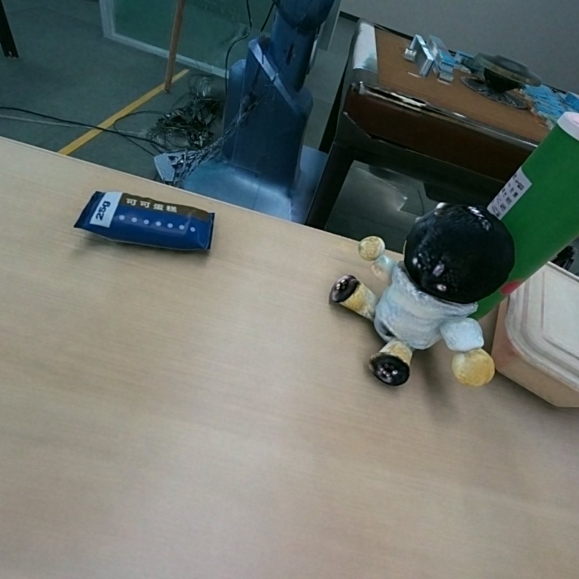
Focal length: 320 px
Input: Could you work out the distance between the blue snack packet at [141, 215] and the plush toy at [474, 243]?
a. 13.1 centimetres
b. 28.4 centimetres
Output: b. 28.4 centimetres
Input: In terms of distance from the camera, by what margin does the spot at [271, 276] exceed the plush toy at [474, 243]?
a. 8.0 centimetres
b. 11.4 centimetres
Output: b. 11.4 centimetres
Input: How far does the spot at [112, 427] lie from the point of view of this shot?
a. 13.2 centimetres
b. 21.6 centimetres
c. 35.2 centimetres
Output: b. 21.6 centimetres
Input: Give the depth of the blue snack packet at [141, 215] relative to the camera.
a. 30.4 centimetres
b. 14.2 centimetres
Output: a. 30.4 centimetres
